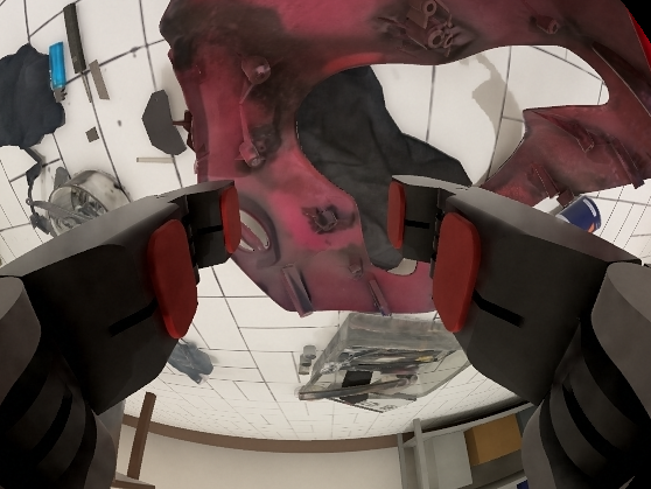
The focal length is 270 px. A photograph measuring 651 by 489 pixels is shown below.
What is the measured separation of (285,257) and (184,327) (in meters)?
0.271

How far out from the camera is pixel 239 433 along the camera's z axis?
1320 mm

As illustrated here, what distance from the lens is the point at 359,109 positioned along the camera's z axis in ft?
0.829

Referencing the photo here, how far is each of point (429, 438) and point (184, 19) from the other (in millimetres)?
1648

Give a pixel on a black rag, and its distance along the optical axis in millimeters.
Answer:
[35, 113], 175 millimeters

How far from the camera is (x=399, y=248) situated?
0.467ft

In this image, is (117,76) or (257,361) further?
(257,361)

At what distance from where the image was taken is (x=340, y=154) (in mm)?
285

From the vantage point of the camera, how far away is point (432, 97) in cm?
25.2

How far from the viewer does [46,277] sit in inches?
1.33

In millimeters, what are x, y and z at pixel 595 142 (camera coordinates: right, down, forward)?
(223, -83, 135)

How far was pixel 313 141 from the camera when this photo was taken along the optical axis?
273mm

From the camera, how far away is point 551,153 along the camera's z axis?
8.11 inches

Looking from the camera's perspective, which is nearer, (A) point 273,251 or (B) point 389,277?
(A) point 273,251

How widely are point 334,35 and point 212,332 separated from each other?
0.554 meters

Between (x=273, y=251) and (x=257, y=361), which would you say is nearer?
(x=273, y=251)

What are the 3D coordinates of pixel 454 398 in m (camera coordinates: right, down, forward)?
(0.569, 0.663, 0.970)

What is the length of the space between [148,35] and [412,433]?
6.667 ft
